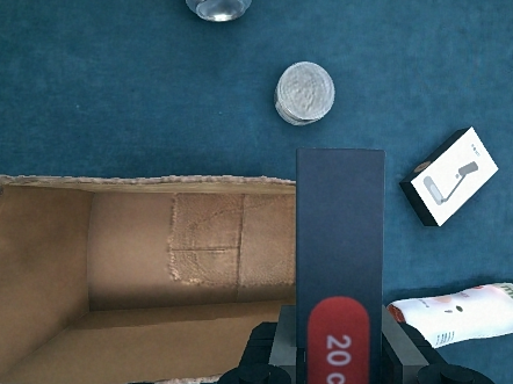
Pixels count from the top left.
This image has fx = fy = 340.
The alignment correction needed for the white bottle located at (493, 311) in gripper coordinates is 8.7 inches right and 3.9 inches down.
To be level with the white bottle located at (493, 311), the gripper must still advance 12.1 inches.
